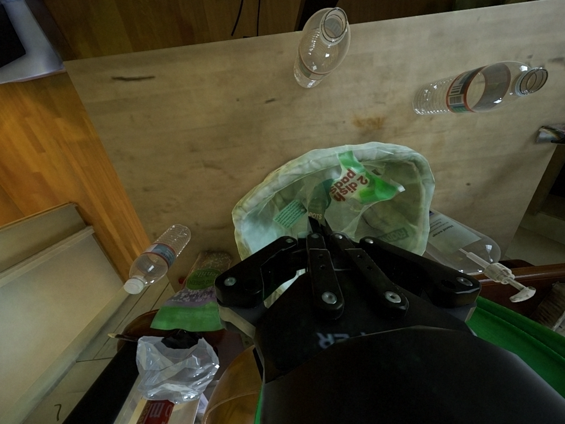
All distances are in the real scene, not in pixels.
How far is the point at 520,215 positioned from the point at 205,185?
864mm

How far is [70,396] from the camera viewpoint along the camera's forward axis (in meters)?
0.443

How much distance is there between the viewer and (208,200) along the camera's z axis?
474mm

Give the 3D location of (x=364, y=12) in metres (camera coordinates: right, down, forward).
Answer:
(0.438, -1.067, 1.004)

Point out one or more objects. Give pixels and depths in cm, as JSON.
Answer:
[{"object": "capped water bottle", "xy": [179, 237], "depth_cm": 45.0}, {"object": "crumpled plastic packaging", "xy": [340, 199], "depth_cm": 17.9}, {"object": "open water bottle", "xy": [330, 51], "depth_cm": 22.1}]

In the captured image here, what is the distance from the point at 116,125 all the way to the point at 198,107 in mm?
181

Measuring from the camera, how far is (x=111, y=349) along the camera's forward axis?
53.5cm

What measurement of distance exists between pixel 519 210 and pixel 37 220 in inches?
89.59

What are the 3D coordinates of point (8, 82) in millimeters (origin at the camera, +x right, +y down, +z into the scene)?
(-1557, -734, 1067)

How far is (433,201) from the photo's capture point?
500mm

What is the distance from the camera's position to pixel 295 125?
40.9 cm

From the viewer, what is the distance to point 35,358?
1083mm

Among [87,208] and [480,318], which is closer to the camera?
[480,318]

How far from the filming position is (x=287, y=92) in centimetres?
38.3

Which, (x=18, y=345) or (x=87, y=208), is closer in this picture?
(x=18, y=345)

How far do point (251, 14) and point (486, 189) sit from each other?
51.27 inches

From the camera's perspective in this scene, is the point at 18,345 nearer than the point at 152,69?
No

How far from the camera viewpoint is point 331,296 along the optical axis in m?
0.075
